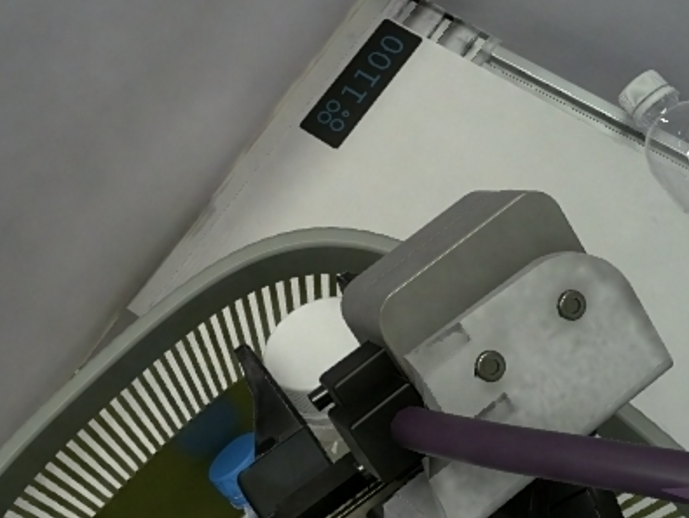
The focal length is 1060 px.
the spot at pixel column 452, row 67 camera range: 78 centimeters.
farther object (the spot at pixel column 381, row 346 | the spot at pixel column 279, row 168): The spot at pixel column 279, row 168.
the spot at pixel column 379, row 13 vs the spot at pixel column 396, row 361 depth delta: 60 centimeters.
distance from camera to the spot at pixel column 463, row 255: 19 centimeters.
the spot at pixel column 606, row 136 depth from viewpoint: 76 centimeters.
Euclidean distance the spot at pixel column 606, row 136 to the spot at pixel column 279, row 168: 23 centimeters.
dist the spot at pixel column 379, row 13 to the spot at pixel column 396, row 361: 63 centimeters.
